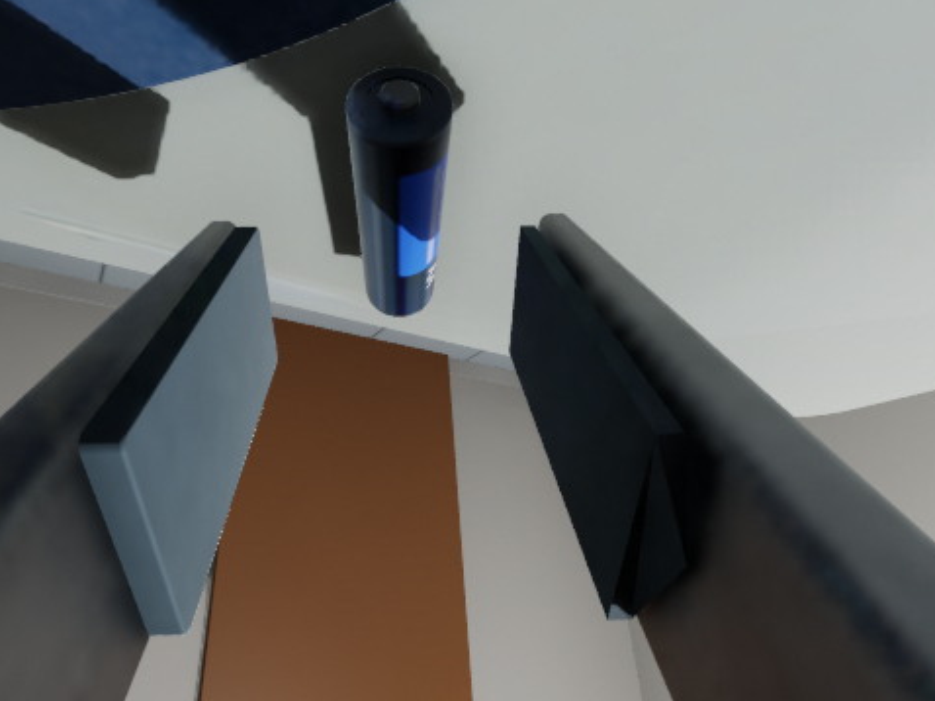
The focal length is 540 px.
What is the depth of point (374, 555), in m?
1.69
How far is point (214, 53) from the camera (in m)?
0.07
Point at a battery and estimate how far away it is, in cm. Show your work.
Pixel: (396, 239)
Opposite edges: (354, 191), (443, 191)
Span in the image = 443 - 354 = 89 px
Real span ≈ 1.3 cm
Distance from the camera = focal length × real span / span in the image = 540 × 1.3 / 89 = 7.9 cm
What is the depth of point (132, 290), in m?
1.65
